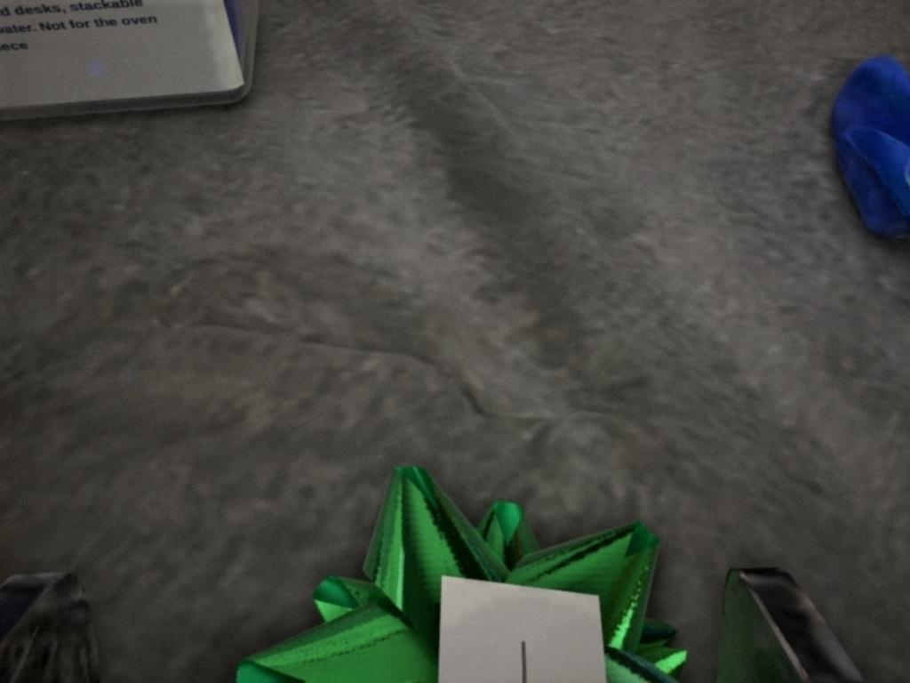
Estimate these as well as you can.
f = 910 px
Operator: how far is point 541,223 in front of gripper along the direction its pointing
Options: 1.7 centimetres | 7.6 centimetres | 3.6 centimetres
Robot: 7.6 centimetres
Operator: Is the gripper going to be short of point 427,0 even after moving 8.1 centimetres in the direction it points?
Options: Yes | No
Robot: Yes
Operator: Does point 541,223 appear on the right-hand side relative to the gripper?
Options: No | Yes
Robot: Yes
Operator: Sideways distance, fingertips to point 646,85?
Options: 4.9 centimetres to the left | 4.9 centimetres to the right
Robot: 4.9 centimetres to the right
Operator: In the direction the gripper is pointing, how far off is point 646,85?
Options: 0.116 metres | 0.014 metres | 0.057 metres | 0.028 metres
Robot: 0.116 metres
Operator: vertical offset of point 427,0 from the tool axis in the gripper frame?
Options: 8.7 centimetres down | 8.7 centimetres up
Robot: 8.7 centimetres up
